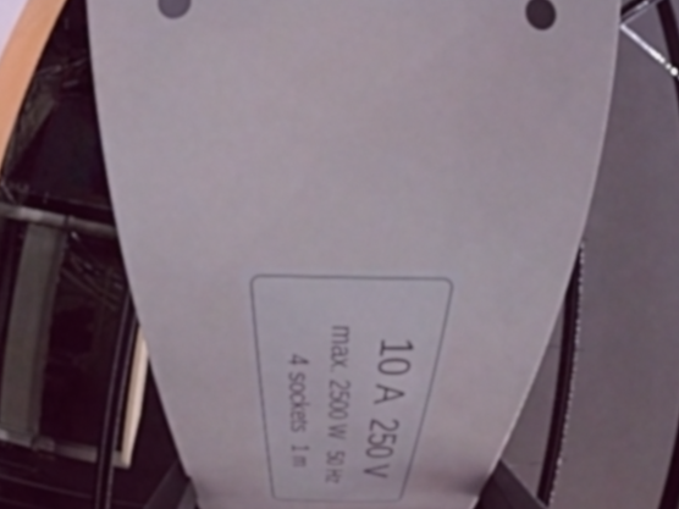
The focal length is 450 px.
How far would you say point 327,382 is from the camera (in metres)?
0.07

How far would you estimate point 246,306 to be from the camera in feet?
0.22

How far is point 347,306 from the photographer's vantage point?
66mm

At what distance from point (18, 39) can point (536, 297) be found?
0.35 meters

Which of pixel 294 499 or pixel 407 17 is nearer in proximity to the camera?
pixel 407 17

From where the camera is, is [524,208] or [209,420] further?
[209,420]

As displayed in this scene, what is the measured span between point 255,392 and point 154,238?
32mm

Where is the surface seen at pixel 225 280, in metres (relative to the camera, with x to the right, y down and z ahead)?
(-0.016, 0.004, 0.064)

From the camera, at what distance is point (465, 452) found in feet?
0.28

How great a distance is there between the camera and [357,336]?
2.71 inches

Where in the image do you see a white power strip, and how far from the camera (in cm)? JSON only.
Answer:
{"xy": [396, 144], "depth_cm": 5.4}

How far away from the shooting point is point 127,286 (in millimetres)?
941

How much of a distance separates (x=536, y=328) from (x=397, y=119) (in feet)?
0.14

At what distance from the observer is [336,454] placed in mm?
84

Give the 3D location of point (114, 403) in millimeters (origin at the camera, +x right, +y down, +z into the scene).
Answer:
(-509, 343, 903)

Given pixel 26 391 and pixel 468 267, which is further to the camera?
pixel 26 391

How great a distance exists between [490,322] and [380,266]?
2.1 centimetres

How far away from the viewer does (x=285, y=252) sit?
0.202 feet
